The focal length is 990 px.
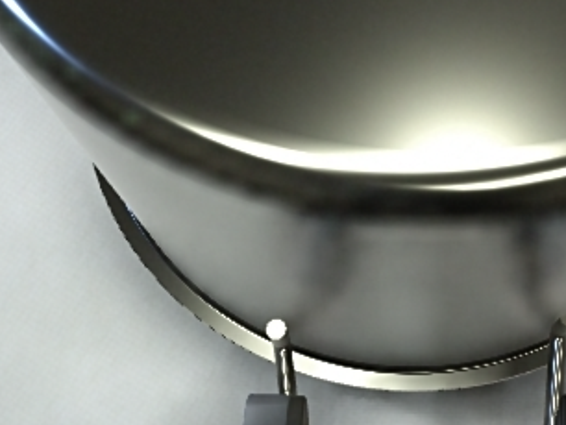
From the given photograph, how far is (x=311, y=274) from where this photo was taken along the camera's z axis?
0.290 ft

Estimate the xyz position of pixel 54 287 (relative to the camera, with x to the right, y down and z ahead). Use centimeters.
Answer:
(-3.3, 1.1, 14.8)

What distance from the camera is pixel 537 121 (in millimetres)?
68

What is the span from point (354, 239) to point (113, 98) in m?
0.02

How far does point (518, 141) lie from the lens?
0.07 meters

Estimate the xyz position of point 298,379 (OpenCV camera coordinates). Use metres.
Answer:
(0.002, 0.024, 0.140)

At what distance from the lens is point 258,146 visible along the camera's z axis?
0.07m

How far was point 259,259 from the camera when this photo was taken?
89 mm

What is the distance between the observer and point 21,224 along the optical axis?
5.93 inches

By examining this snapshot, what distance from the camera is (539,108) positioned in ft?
0.23

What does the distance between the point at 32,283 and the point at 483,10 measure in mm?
96

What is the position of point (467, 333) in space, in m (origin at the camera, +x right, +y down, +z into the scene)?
(0.020, 0.013, 0.109)

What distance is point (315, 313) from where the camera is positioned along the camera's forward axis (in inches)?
4.15

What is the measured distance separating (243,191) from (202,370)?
0.07m

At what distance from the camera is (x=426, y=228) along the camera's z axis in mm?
70
